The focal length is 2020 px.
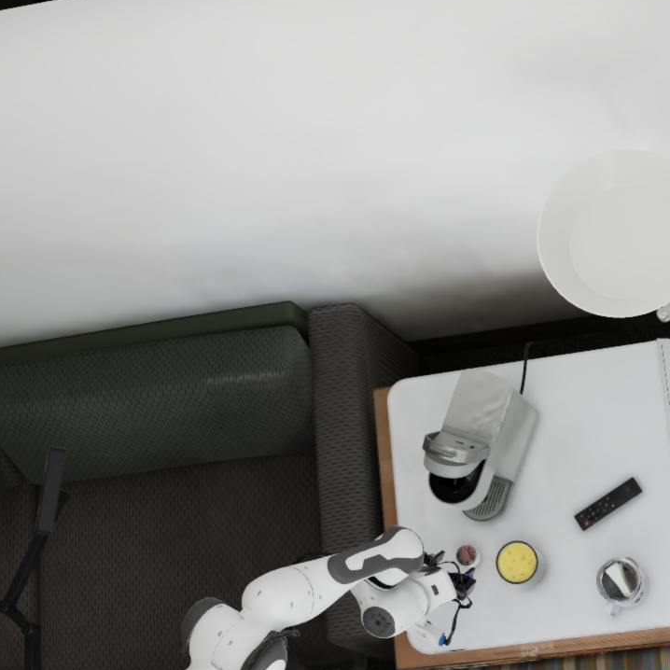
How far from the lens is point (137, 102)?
3.333 m

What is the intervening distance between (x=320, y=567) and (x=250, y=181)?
0.744 meters

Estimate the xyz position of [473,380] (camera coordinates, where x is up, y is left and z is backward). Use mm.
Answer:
(-93, -283, -4127)

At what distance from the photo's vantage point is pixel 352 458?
453.4 centimetres

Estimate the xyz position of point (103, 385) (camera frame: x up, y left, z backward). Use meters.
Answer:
(-0.115, 0.525, -4.602)

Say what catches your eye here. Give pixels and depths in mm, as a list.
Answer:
- dark cylindrical container (519, 572): 4214 mm
- gray coffee maker (480, 486): 4105 mm

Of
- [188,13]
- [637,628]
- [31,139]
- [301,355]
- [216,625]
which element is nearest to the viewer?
[188,13]

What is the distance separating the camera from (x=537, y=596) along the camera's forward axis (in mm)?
4285

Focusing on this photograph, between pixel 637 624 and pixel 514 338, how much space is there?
107.1cm

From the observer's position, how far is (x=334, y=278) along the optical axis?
4.490m

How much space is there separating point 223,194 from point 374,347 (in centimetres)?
95.8

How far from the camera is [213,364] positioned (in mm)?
4537

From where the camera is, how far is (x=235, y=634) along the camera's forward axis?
372.7cm

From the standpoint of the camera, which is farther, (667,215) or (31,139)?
(31,139)

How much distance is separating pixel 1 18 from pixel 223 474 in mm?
2036

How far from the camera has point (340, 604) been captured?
4.466 meters

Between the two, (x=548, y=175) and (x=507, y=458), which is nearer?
(x=548, y=175)

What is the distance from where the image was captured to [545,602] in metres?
4.277
